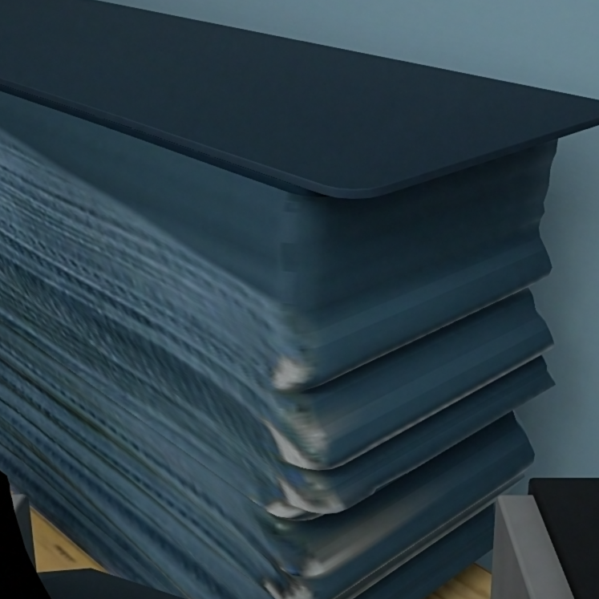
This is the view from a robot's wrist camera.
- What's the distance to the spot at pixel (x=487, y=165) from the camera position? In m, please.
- It's roughly 0.240 meters from the lens.
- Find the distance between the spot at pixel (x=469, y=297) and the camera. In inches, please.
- It's roughly 9.8 inches from the lens.
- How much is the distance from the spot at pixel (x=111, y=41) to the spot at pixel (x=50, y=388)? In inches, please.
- Straight line: 4.7 inches.
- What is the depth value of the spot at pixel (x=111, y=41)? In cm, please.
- The depth is 33.6 centimeters.
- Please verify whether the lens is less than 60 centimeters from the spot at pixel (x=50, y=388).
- yep
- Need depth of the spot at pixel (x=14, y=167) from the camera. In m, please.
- Close to 0.299 meters.
